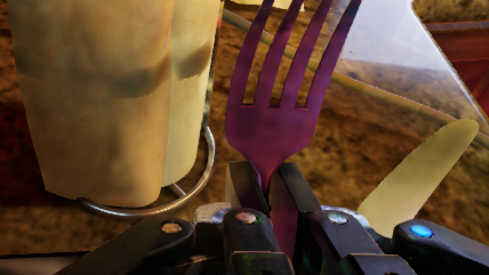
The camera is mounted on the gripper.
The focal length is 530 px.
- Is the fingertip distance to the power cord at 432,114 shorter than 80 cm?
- Yes.
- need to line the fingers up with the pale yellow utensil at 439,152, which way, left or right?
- Right.
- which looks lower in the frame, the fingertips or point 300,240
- Point 300,240.
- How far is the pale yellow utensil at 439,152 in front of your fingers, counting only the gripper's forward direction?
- 1.4 cm.
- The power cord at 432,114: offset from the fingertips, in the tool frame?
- Right by 19.5 cm, down by 5.7 cm and forward by 26.5 cm.
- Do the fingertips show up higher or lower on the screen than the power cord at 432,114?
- Lower.
